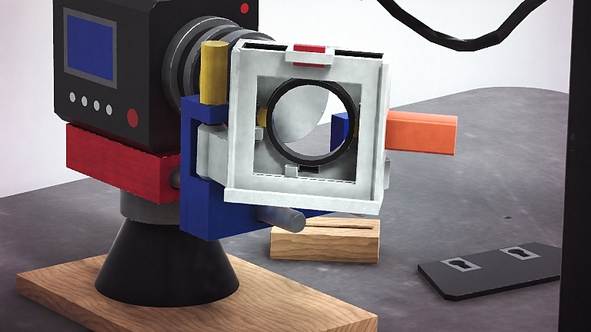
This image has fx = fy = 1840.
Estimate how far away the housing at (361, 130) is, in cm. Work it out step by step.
True size ~ 11.7 cm
Edges: (228, 120), (455, 138)
Apparent size = sqrt((455 - 228)**2 + (138 - 120)**2) = 228 px
Depth = focal length * true size / apparent size = 1840 * 11.7 / 228 = 94.4 cm
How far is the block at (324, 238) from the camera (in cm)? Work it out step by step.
True size ~ 7.3 cm
Edges: (270, 236), (379, 241)
Apparent size = sqrt((379 - 270)**2 + (241 - 236)**2) = 109 px
Depth = focal length * true size / apparent size = 1840 * 7.3 / 109 = 123.2 cm
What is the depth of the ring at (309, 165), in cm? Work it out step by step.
True size ~ 4.9 cm
Edges: (278, 152), (343, 88)
Apparent size = sqrt((343 - 278)**2 + (152 - 88)**2) = 91 px
Depth = focal length * true size / apparent size = 1840 * 4.9 / 91 = 99.1 cm
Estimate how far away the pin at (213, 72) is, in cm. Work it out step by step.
True size ~ 3.4 cm
Edges: (213, 105), (214, 40)
Apparent size = sqrt((214 - 213)**2 + (105 - 40)**2) = 65 px
Depth = focal length * true size / apparent size = 1840 * 3.4 / 65 = 96.2 cm
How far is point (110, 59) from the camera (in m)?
1.074
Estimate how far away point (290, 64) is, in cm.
93.4
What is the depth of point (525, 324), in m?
1.118
